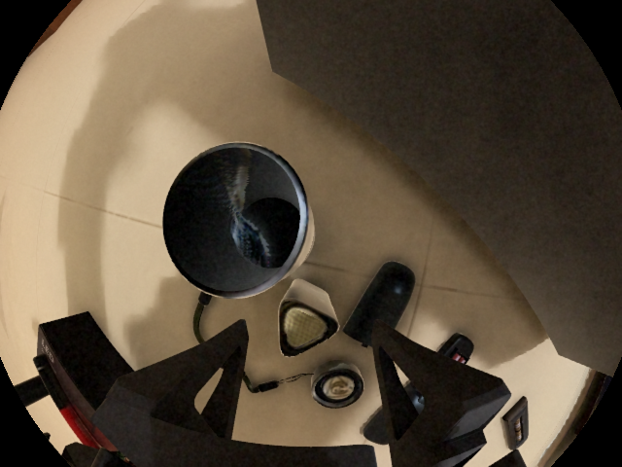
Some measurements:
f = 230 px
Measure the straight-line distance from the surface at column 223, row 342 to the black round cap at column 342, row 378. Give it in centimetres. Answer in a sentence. Measured point to point, the surface at column 223, row 342 and the black round cap at column 342, row 378 are 15 cm apart.
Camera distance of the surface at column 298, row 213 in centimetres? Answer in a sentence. From the viewpoint of this photo, the surface at column 298, row 213 is 14 cm away.
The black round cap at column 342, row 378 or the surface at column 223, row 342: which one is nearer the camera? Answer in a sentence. Of the black round cap at column 342, row 378 and the surface at column 223, row 342, the lower depth value goes to the surface at column 223, row 342.
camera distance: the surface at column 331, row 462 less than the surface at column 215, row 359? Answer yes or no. Yes.
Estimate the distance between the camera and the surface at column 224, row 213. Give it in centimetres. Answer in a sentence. In camera coordinates, the surface at column 224, row 213 has a depth of 11 cm.
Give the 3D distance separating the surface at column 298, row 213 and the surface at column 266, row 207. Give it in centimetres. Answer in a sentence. The straight-line distance between the surface at column 298, row 213 and the surface at column 266, row 207 is 2 cm.
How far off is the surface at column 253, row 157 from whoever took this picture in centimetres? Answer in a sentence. The camera sees the surface at column 253, row 157 at a depth of 7 cm.
